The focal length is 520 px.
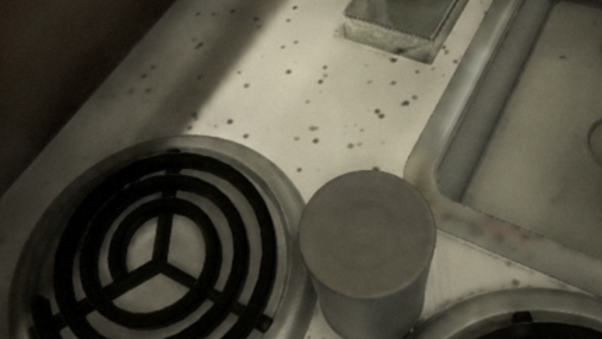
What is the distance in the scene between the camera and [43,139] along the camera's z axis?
10.73 inches

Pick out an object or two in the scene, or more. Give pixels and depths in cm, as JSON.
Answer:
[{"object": "grey cylinder", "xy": [353, 274], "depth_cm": 15.0}]

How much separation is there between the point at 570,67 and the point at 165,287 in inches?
11.07

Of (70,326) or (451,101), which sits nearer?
(70,326)

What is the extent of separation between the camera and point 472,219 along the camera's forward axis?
0.710 feet

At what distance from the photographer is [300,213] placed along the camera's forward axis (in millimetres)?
219

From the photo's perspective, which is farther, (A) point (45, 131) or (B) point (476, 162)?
(B) point (476, 162)

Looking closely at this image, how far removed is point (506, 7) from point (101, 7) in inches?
8.39

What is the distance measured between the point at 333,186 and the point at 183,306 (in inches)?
3.14

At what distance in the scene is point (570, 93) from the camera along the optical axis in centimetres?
32.1

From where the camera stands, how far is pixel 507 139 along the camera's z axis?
0.311 m

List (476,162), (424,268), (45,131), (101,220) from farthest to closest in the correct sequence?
(476,162)
(45,131)
(101,220)
(424,268)

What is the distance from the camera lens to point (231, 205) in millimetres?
218

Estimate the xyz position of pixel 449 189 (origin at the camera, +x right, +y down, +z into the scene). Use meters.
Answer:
(0.076, 0.010, 0.264)

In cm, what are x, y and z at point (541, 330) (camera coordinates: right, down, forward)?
(8.2, 5.5, 17.5)

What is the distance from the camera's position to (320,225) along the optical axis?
160mm

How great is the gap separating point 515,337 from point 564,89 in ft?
0.671

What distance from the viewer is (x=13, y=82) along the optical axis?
246 mm
